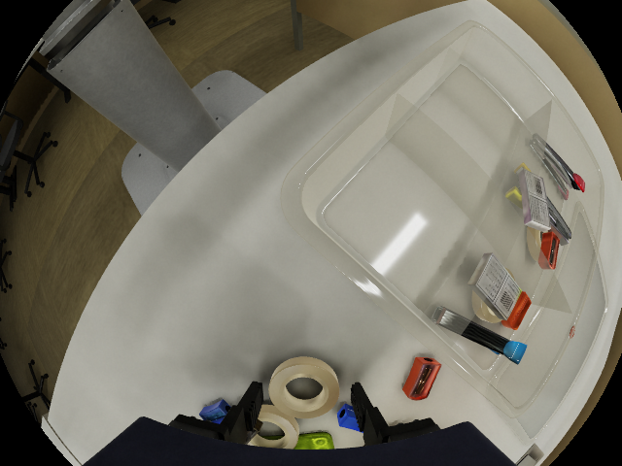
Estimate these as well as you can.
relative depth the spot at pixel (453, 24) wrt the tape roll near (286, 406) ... 0.060 metres.
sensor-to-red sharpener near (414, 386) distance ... 0.131 metres.
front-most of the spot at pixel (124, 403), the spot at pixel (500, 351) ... The spot at pixel (500, 351).
